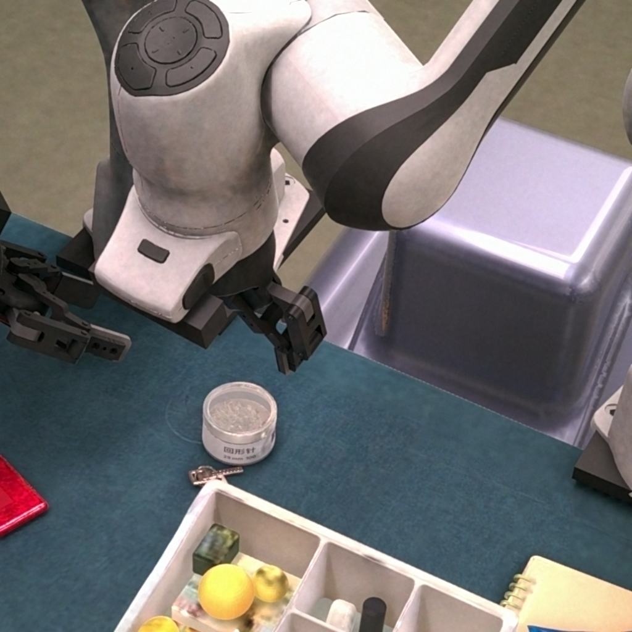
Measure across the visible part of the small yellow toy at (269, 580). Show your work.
Physical size ≈ 2.3 cm
Edge pixels: (266, 565), (274, 601)
Size in the image = sqrt((274 - 266)^2 + (601 - 565)^2) = 37 px
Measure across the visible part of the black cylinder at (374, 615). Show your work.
Physical size ≈ 1.5 cm
Edge pixels: (361, 613), (385, 617)
Size in the image = sqrt((385 - 361)^2 + (617 - 613)^2) = 24 px
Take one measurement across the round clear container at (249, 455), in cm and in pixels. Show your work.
Physical size ≈ 5.7 cm
Edge pixels: (203, 441), (273, 446)
Size in the image = sqrt((273 - 203)^2 + (446 - 441)^2) = 70 px
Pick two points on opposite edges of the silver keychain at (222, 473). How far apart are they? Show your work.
Physical size ≈ 4.4 cm
Edge pixels: (189, 477), (243, 471)
Size in the image = sqrt((243 - 189)^2 + (477 - 471)^2) = 54 px
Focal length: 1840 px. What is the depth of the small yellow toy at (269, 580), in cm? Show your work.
Depth = focal length * physical size / size in the image = 1840 * 2.3 / 37 = 114.4 cm
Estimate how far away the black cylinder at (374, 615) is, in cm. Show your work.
Depth = focal length * physical size / size in the image = 1840 * 1.5 / 24 = 115.0 cm
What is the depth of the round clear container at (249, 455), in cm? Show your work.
Depth = focal length * physical size / size in the image = 1840 * 5.7 / 70 = 149.8 cm
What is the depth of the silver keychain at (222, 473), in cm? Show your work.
Depth = focal length * physical size / size in the image = 1840 * 4.4 / 54 = 149.9 cm
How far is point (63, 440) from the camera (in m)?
1.503
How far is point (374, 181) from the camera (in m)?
1.060
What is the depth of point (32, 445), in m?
1.497
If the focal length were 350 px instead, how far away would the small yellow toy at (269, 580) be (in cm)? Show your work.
Depth = focal length * physical size / size in the image = 350 * 2.3 / 37 = 21.8 cm
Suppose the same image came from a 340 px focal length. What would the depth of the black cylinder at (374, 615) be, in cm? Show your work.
Depth = focal length * physical size / size in the image = 340 * 1.5 / 24 = 21.2 cm
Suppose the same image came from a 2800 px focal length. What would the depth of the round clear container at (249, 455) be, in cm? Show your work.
Depth = focal length * physical size / size in the image = 2800 * 5.7 / 70 = 228.0 cm
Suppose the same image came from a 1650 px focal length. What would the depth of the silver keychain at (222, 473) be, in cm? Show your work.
Depth = focal length * physical size / size in the image = 1650 * 4.4 / 54 = 134.4 cm
